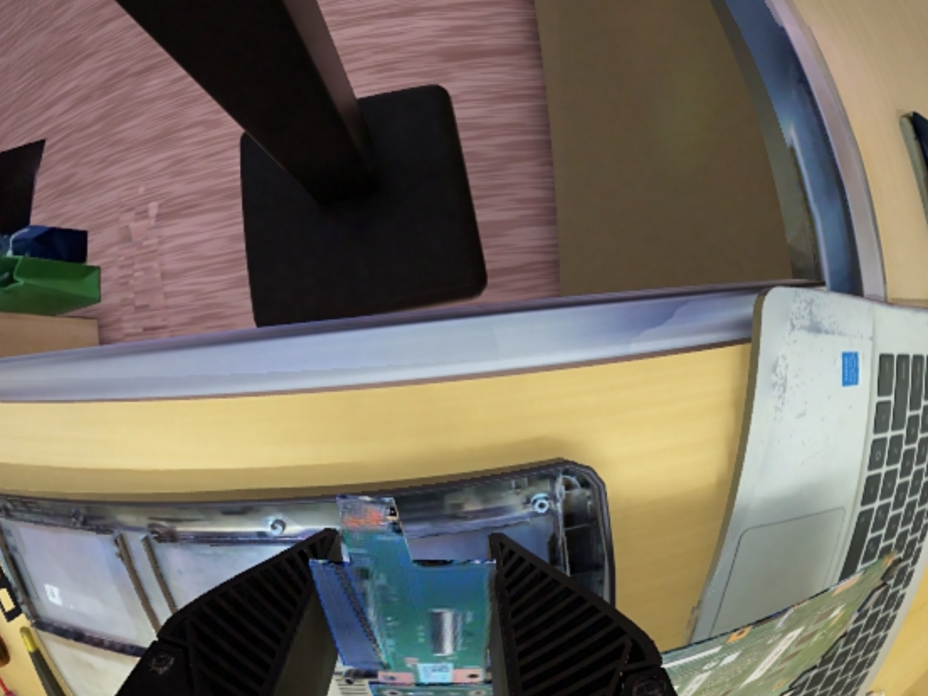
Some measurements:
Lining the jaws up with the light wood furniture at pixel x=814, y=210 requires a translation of 9 inches right and 4 inches up.
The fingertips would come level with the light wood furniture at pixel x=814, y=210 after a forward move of 4 inches.
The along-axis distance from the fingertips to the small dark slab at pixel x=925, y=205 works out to 3 inches.
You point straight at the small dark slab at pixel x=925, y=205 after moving 12 inches right and 5 inches up.
